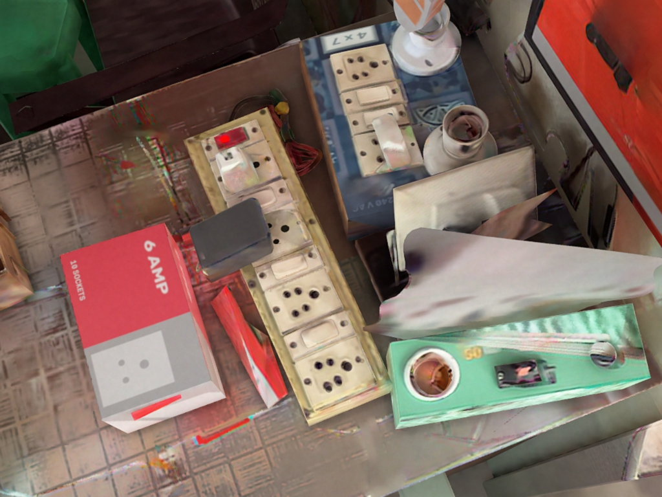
Q1. Out of the cable hank seen at x=278, y=105 and the dark grey charger plug seen at x=241, y=244, which one is the farther away?
Options: the cable hank | the dark grey charger plug
A1. the cable hank

Q2. Determine the distance from the dark grey charger plug seen at x=241, y=244 to the brownish pointed flat scrap seen at x=509, y=227.
Options: 34.8 cm | 22.5 cm
A2. 22.5 cm

Q3. How far from the camera would you say the flat red packet seen at x=237, y=327 is?
Options: 27.5 cm | 69.7 cm | 43.8 cm | 111.0 cm
A3. 69.7 cm

Q4. Which of the extension socket board seen at x=294, y=317 and the spot at x=172, y=135 is at the greater distance from the camera?
Options: the spot at x=172, y=135 | the extension socket board seen at x=294, y=317
A4. the spot at x=172, y=135

